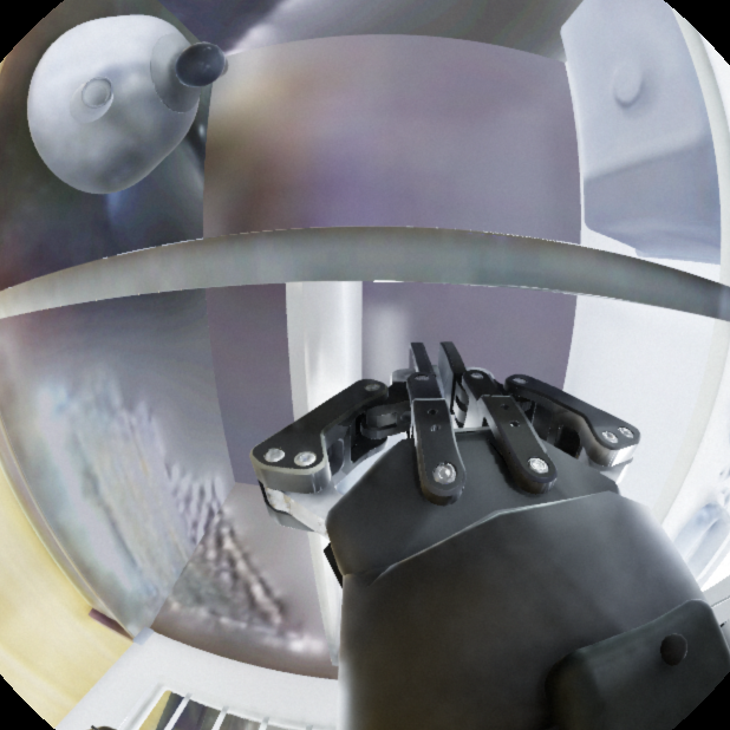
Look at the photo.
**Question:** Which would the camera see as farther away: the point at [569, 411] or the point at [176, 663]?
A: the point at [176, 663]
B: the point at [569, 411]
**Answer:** A: the point at [176, 663]

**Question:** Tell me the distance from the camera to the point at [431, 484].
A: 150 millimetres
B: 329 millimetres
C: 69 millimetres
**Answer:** C: 69 millimetres

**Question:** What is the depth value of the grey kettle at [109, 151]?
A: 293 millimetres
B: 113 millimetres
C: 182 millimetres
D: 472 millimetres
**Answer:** B: 113 millimetres

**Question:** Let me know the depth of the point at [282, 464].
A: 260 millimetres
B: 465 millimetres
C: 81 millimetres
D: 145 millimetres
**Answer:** C: 81 millimetres

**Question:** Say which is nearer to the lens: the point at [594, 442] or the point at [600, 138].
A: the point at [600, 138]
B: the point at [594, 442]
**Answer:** B: the point at [594, 442]

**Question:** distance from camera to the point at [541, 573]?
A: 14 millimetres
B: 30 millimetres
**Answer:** B: 30 millimetres

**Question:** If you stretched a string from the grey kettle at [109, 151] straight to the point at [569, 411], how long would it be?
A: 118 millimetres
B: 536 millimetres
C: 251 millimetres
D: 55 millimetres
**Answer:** C: 251 millimetres

